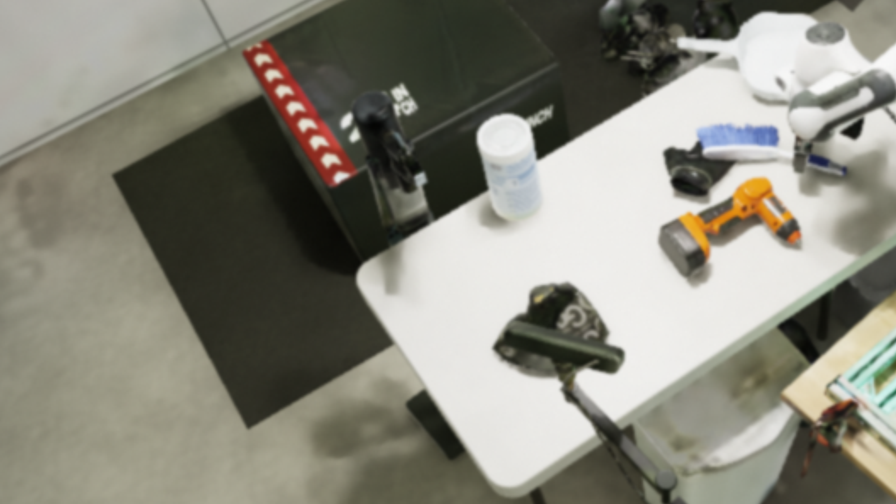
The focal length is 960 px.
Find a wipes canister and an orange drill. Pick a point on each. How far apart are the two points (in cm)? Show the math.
Wipes canister: pixel (525, 190), depth ≈ 194.8 cm
Orange drill: pixel (757, 199), depth ≈ 191.5 cm
Gap in the image plane ≈ 46.4 cm
Depth gap = 194.8 - 191.5 = 3.3 cm
Distance = √(gap in the image plane² + depth gap²) = √(46.4² + 3.3²) = 46.5 cm
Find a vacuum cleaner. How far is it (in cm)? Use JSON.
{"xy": [386, 145], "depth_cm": 178.7}
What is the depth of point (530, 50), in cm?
277.9
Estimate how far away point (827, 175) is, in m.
2.002
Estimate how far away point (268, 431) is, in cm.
281.4
